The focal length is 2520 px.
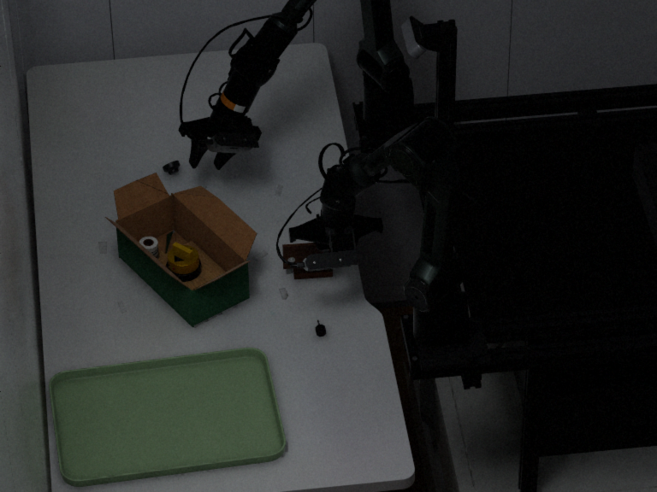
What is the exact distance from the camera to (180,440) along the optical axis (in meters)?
4.214

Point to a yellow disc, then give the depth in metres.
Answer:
(187, 256), 4.468 metres

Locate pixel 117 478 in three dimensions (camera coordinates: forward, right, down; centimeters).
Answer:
(413.8, -34.7, 38.3)

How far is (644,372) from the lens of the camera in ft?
15.318

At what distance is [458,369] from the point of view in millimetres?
4306

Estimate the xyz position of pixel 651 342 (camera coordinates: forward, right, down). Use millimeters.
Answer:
(4324, 555, 167)

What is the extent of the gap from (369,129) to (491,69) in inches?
19.52

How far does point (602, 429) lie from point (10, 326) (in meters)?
1.743

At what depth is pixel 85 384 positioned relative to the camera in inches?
169.87

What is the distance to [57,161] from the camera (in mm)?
4767

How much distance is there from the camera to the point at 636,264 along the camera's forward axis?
451.0 cm

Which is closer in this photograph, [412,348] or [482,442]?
[412,348]

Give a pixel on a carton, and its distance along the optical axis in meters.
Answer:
(140,197), 4.525 meters

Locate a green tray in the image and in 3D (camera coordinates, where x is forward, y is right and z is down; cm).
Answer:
[241, 410], at (426.5, -14.7, 27.9)

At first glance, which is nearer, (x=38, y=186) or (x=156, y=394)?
(x=156, y=394)

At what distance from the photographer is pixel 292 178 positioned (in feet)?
15.502

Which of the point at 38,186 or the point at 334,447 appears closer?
the point at 334,447

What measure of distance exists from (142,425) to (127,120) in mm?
830

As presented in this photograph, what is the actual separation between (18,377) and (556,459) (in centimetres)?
164.4

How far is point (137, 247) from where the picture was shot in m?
4.469
